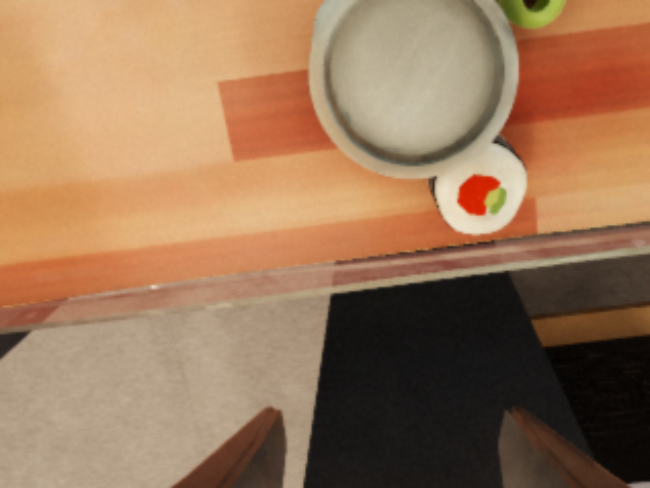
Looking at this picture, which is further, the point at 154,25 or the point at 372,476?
the point at 372,476

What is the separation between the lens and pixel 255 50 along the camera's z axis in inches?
10.49

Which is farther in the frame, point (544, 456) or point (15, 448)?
point (15, 448)

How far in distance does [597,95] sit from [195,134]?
5.96 inches

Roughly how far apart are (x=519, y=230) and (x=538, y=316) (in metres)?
0.43

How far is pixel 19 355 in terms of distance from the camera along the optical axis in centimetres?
92.6

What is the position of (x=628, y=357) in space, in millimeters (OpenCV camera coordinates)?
(277, 104, 635)

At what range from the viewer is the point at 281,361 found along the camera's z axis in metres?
0.91

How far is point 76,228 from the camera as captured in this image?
0.29 m

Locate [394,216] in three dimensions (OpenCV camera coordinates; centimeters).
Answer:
(2.8, -1.1, 28.4)

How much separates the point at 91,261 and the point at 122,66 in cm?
8.0

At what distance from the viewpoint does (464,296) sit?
0.52 metres

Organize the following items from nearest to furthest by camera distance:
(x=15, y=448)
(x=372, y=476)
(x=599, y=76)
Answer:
(x=599, y=76) < (x=372, y=476) < (x=15, y=448)

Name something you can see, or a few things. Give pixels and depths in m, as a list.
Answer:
- sushi (482, 197): 0.248 m
- small pot (409, 35): 0.236 m

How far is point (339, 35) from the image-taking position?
0.24 m

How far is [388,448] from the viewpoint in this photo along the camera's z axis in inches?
14.35

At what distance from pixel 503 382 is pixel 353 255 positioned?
16.3 centimetres

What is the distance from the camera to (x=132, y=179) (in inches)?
11.26
